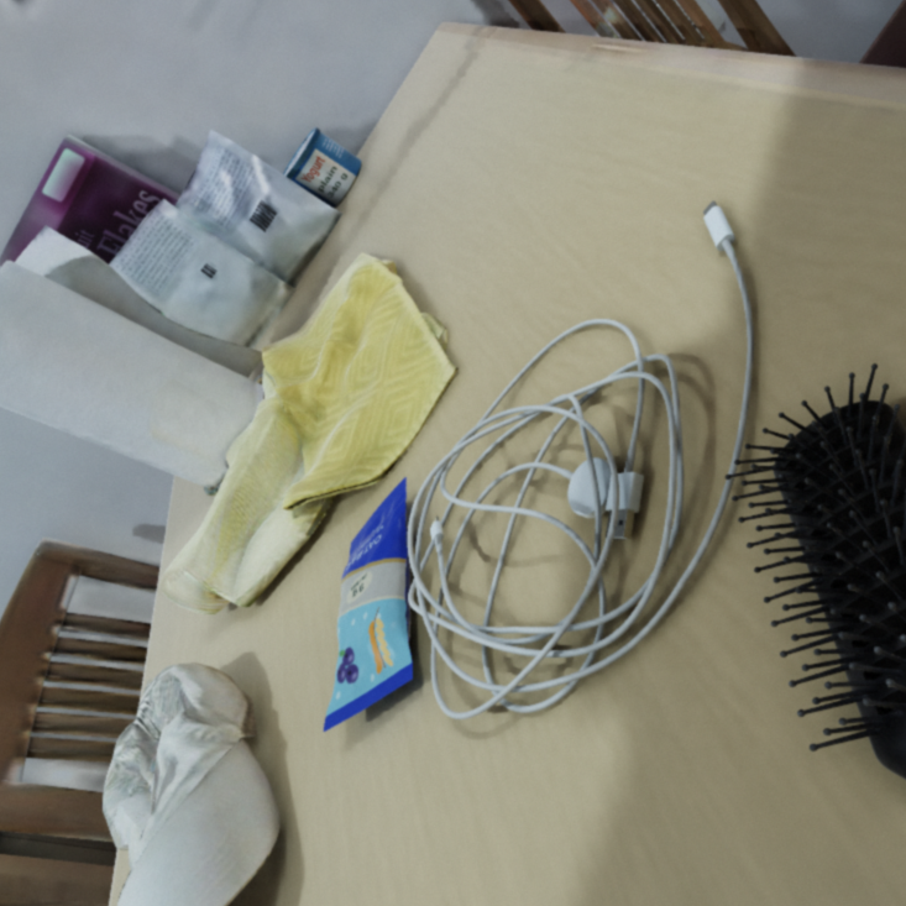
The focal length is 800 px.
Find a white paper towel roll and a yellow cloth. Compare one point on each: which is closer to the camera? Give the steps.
White paper towel roll: pixel (68, 307), depth: about 80.4 cm
Yellow cloth: pixel (347, 382), depth: about 68.4 cm
Depths: 68.4 < 80.4
Closer to the camera: yellow cloth
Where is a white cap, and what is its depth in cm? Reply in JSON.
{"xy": [190, 836], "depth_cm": 43.3}
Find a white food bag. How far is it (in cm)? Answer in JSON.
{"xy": [231, 305], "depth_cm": 108.2}
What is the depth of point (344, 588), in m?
0.483
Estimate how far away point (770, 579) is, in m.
0.274
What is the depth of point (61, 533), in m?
1.267
